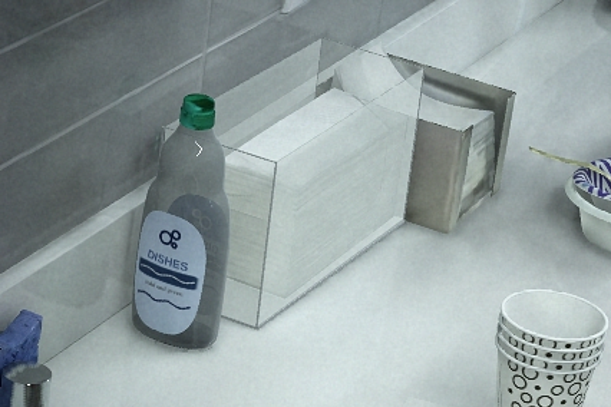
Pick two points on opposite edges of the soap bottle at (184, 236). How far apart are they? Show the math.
True span ≈ 8.2 cm
Endpoints: (139, 230), (230, 242)
Span in pixels = √((230 - 139)² + (242 - 230)²) = 92 px
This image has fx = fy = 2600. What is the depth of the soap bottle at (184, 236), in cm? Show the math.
Distance from the camera = focal length · true span / span in pixels = 2600 · 8.2 / 92 = 231.7 cm
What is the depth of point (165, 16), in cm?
227.5
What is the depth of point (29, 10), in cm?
204.8
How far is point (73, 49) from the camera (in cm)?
213.6
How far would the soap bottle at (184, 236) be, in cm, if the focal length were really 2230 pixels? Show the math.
Distance from the camera = focal length · true span / span in pixels = 2230 · 8.2 / 92 = 198.8 cm
